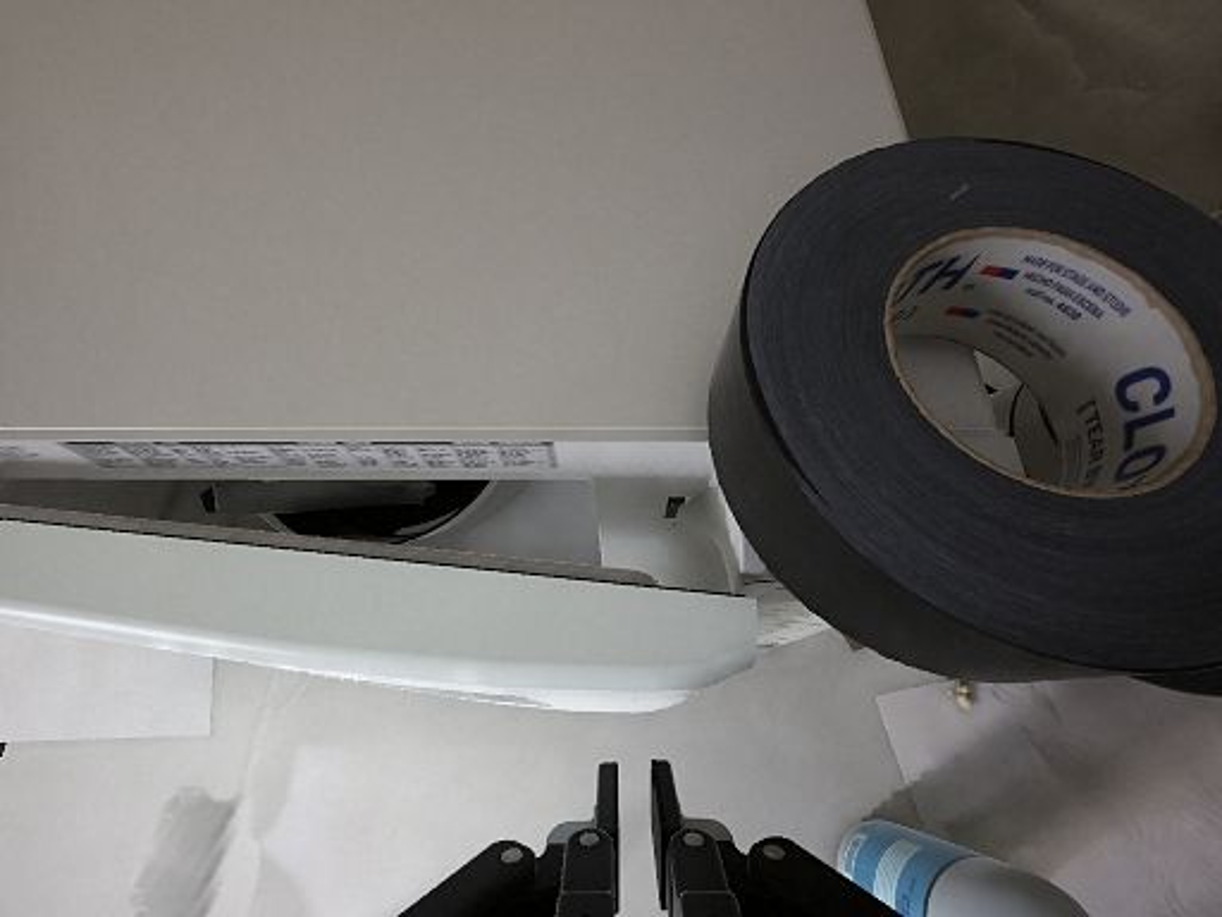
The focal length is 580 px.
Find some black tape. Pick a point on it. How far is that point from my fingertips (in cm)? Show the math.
Where the fingertips would meet: at (634, 792), depth ≈ 18.6 cm
Black tape: at (1046, 564), depth ≈ 12.2 cm
Ahead = object depth − fingertip depth = 12.2 − 18.6 = -6.4 cm
Right of the fingertips ≈ 8.4 cm
Down from the fingertips ≈ -8.6 cm
Straight-line distance = √(ahead² + right² + down²) = √((-6.4)² + 8.4² + (-8.6)²) = 13.6 cm
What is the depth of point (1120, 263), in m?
0.15
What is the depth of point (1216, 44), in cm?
42.8
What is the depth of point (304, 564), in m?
0.18
